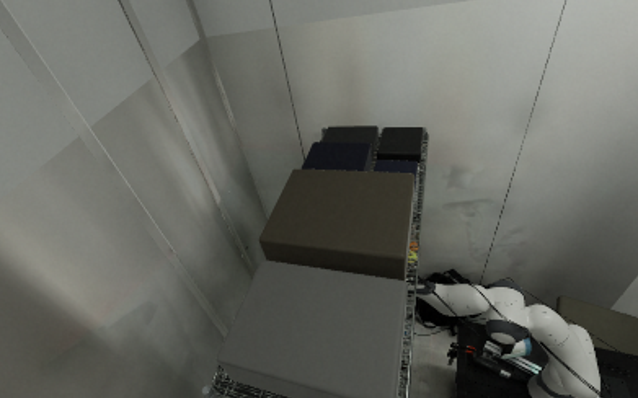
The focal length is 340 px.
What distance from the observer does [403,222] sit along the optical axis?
1042 millimetres

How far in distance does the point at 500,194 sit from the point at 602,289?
1056 millimetres

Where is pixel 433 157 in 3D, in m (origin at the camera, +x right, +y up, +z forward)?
(0.602, 0.220, 1.856)

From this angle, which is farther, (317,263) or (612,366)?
(612,366)

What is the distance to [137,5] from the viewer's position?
1245mm

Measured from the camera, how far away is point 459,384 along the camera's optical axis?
159.8 centimetres

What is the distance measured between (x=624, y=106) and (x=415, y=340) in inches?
72.53

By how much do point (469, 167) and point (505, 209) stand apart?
1.229ft

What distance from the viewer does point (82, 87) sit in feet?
3.388

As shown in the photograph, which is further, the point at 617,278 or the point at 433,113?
the point at 617,278

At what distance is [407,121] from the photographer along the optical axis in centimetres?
174.3

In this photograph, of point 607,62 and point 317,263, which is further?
point 607,62

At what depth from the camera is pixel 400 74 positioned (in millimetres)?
1587

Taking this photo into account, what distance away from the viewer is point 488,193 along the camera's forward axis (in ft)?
6.377

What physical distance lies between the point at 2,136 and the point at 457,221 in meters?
2.140

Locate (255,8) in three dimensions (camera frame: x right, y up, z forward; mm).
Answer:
(-291, 853, 1509)

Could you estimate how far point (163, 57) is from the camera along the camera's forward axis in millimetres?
1390

